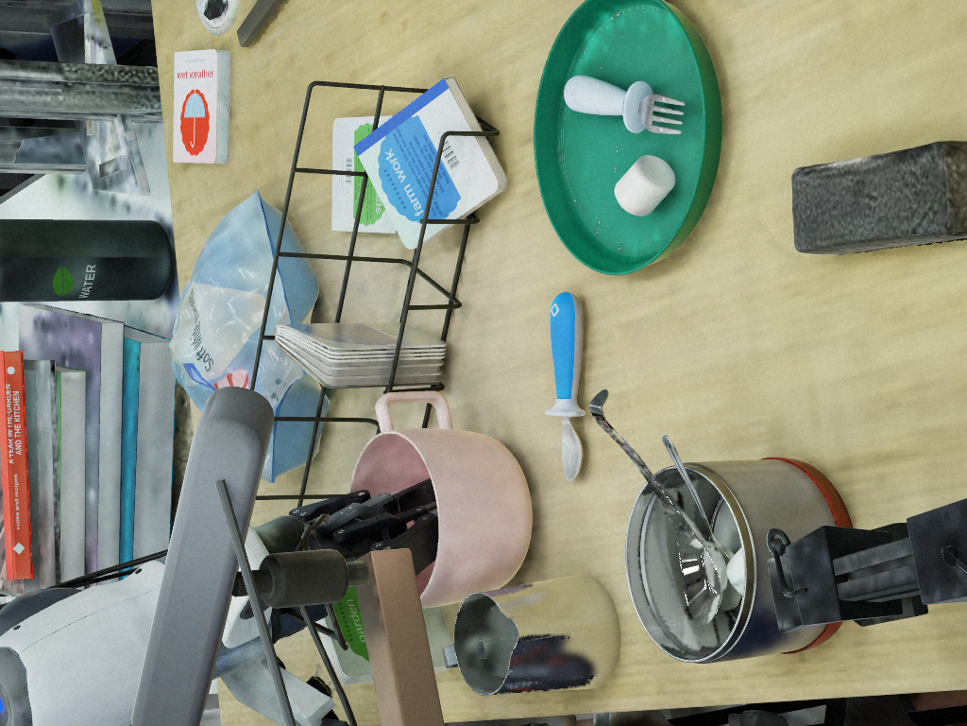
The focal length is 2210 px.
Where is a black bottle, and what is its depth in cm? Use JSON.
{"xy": [42, 259], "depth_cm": 207.6}
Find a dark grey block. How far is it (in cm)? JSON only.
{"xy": [924, 180], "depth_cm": 117.5}
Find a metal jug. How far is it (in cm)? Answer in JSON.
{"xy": [567, 630], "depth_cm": 144.0}
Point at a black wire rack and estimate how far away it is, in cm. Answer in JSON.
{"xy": [411, 282], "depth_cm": 157.6}
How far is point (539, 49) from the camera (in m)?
1.528
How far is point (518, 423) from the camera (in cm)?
156.1
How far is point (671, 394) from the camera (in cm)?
141.3
